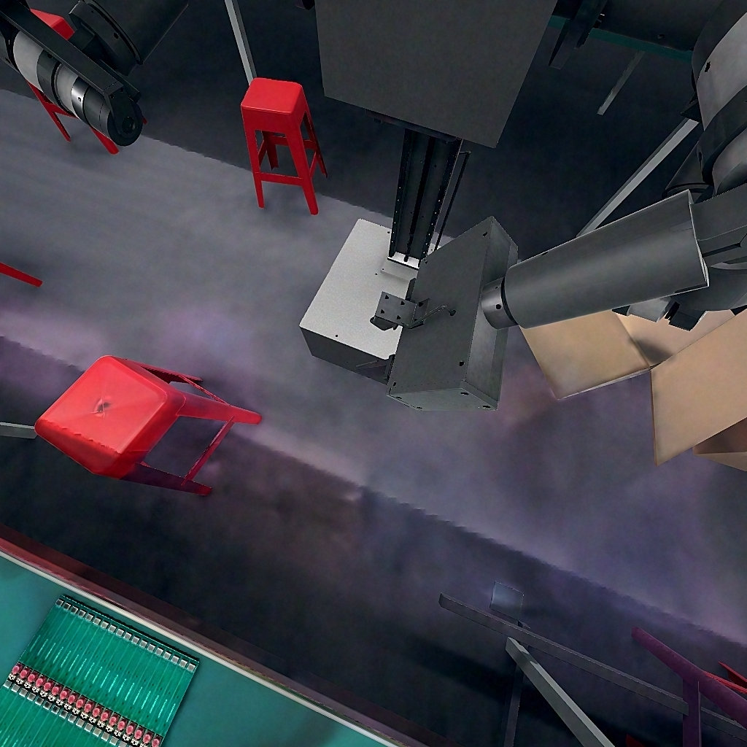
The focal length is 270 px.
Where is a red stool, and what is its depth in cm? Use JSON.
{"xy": [84, 423], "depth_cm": 71.0}
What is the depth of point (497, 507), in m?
1.130
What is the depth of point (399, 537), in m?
1.078
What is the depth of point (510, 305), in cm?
18.4
